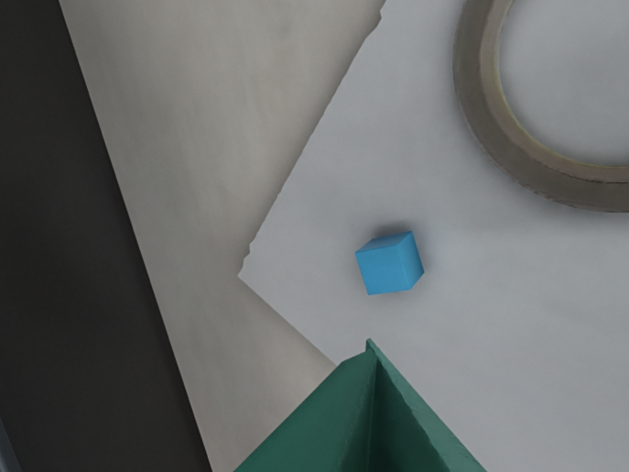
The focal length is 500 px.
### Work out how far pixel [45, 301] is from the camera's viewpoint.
0.267m

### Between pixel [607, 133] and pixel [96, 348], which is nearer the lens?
pixel [607, 133]

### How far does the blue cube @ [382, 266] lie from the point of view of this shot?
0.207m

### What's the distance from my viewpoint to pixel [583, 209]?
0.179m

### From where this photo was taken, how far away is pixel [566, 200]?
0.181m

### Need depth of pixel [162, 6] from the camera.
0.257m

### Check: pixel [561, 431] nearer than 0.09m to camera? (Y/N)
N

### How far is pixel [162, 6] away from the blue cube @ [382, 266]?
0.177m

